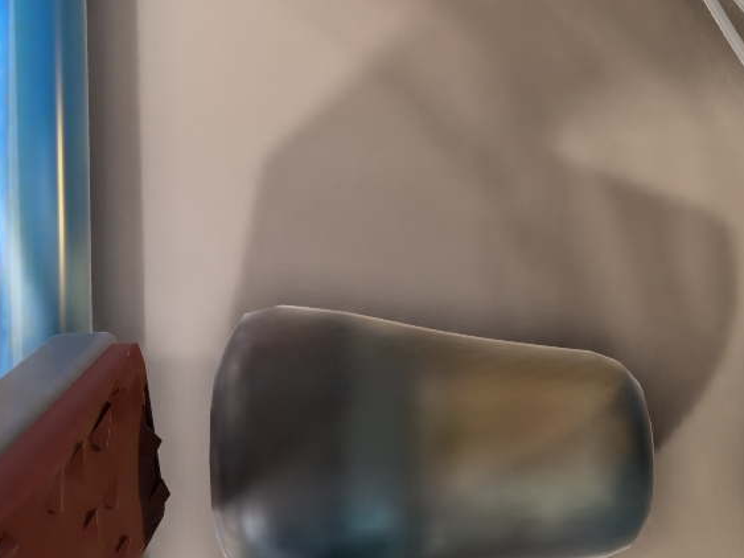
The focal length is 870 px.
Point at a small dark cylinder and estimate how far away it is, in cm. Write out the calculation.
Location: (405, 446)
Edge pixels: (208, 452), (654, 452)
Size in the image = 654 - 208 = 446 px
True size ≈ 3.7 cm
Depth = focal length * true size / size in the image = 870 * 3.7 / 446 = 7.2 cm
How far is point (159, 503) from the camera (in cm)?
7.6
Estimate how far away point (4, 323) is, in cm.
8.4
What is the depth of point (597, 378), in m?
0.07
